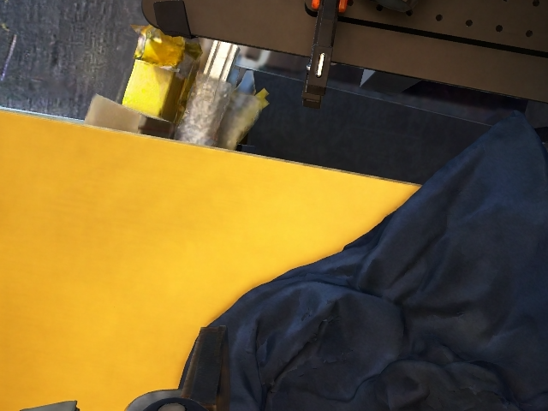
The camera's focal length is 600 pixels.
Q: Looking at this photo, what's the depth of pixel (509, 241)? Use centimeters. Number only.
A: 52.7
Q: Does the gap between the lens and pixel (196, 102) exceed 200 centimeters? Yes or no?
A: no
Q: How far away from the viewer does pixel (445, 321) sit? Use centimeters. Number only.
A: 53.7
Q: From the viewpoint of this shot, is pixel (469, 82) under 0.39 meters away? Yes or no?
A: no
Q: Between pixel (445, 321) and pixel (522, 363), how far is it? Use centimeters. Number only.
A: 7.7
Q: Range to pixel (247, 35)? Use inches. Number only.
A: 20.8
